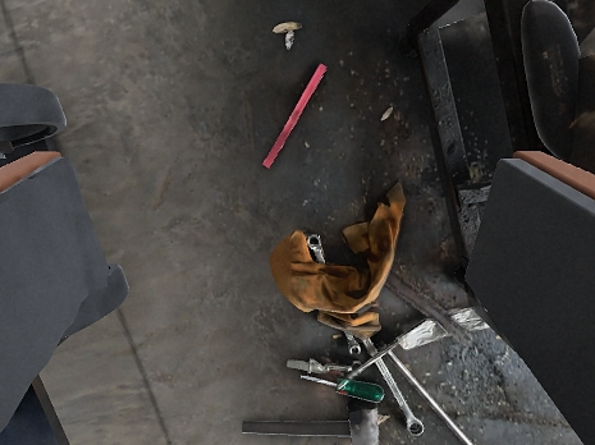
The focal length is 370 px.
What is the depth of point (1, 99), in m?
0.405
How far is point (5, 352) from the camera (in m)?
0.048
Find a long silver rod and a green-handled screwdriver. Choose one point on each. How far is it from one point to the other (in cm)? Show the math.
Long silver rod: at (453, 426), depth ≈ 60.6 cm
Green-handled screwdriver: at (358, 391), depth ≈ 59.3 cm
Difference in the image plane ≈ 17.1 cm
Depth difference = 60.6 - 59.3 = 1.3 cm
Straight-line distance = √(difference in the image plane² + depth difference²) = √(17.1² + 1.3²) = 17.1 cm
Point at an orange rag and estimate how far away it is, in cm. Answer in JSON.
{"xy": [323, 285], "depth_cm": 56.3}
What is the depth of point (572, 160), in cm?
25.9
